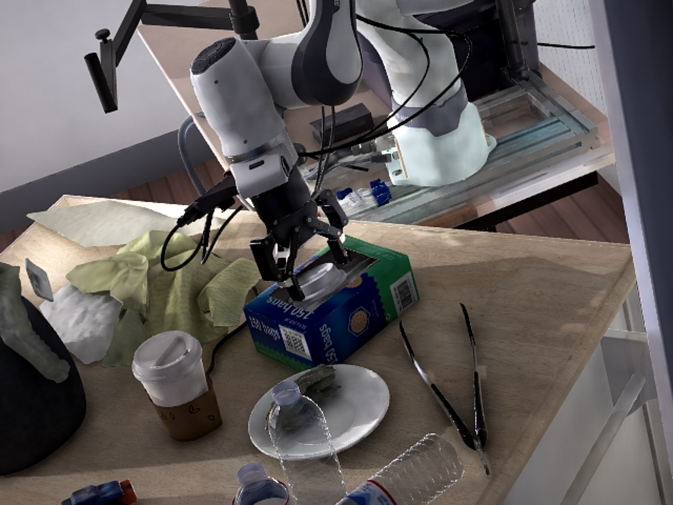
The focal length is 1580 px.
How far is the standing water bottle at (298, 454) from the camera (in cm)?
174.6
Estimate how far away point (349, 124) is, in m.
2.836
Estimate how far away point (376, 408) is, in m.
1.955
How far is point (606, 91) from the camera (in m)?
1.417
